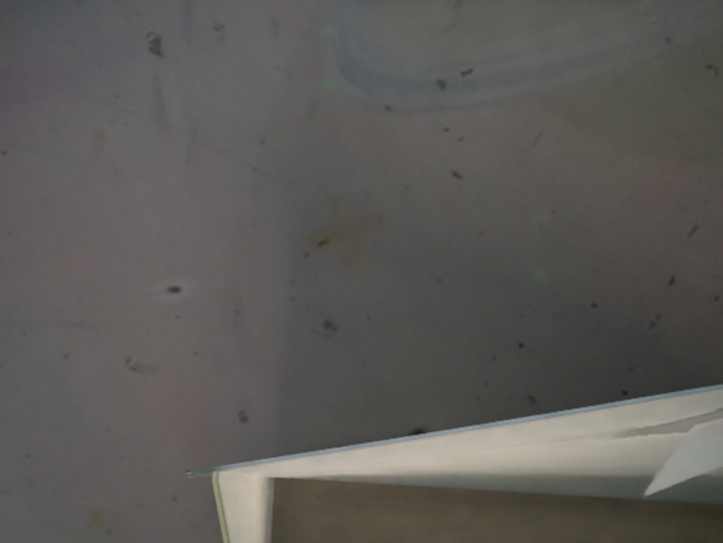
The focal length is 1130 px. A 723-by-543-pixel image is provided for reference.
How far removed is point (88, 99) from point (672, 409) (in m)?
0.289

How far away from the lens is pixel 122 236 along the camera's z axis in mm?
343

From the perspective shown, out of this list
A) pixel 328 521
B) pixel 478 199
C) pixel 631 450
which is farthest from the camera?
pixel 478 199

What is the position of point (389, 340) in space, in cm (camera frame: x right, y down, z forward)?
(0.8, 2.1, 34.1)

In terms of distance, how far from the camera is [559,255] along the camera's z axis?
1.139ft

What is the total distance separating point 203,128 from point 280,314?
63mm

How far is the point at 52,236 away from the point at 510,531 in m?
0.162

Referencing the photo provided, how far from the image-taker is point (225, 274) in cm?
34.3

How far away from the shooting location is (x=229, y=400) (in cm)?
33.7

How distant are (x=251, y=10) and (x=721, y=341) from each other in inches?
6.94

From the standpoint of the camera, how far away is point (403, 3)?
0.357m

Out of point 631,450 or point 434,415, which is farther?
point 434,415

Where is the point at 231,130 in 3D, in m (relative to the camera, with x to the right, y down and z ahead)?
(-0.040, -0.044, 0.349)

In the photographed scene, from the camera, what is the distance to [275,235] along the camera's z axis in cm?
34.5

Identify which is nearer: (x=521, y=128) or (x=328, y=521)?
(x=328, y=521)

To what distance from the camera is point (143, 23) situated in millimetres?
354

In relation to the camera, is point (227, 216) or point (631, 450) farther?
point (227, 216)

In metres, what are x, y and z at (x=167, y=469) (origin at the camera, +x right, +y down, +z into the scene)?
(-0.058, 0.059, 0.333)

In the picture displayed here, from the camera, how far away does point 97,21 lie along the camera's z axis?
1.158 feet

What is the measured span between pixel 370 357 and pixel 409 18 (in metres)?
0.107

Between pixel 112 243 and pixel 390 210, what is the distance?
8.6cm

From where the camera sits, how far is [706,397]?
80mm

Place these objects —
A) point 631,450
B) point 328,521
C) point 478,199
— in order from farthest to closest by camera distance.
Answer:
point 478,199 → point 328,521 → point 631,450
